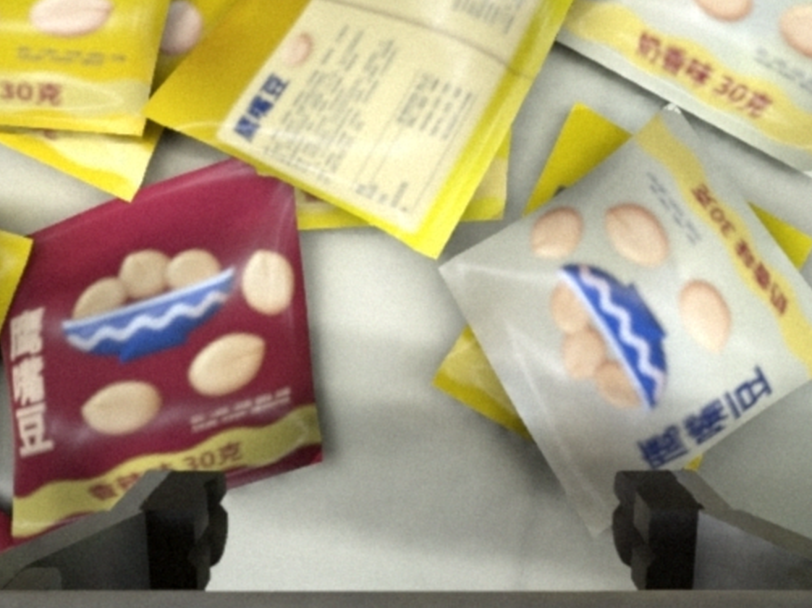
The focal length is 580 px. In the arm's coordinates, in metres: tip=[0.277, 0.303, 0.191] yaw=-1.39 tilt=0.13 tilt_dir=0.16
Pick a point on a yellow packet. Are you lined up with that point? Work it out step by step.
Yellow packet: at (390, 78)
Where the gripper would land: (416, 394)
Offset right in the picture ≈ -0.008 m
Offset up in the picture ≈ 0.107 m
Picture right, in the arm's axes = (cos(yaw), sin(yaw)) = (cos(-1.39), sin(-1.39)) = (0.180, -0.984)
Picture up, in the arm's axes = (-sin(yaw), cos(yaw)) = (0.984, 0.180)
Move = offset right × picture right + offset up × picture up = -0.008 × (0.180, -0.984) + 0.107 × (0.984, 0.180) = (0.104, 0.027) m
New position = tip + move = (0.277, 0.303) + (0.104, 0.027) = (0.381, 0.330) m
Length of the move = √(0.104² + 0.027²) = 0.107 m
Lined up (within 0.02 m)? 0.107 ≥ 0.02, so no
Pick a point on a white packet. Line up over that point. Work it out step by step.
White packet: at (634, 272)
Where the gripper would land: (416, 394)
Offset right in the picture ≈ 0.067 m
Offset up in the picture ≈ 0.046 m
Picture right, in the arm's axes = (cos(yaw), sin(yaw)) = (cos(-1.39), sin(-1.39)) = (0.180, -0.984)
Picture up, in the arm's axes = (-sin(yaw), cos(yaw)) = (0.984, 0.180)
Move = offset right × picture right + offset up × picture up = 0.067 × (0.180, -0.984) + 0.046 × (0.984, 0.180) = (0.057, -0.058) m
New position = tip + move = (0.277, 0.303) + (0.057, -0.058) = (0.334, 0.245) m
Length of the move = √(0.057² + (-0.058)²) = 0.081 m
Lined up to begin with (within 0.02 m)? 0.081 ≥ 0.02, so no
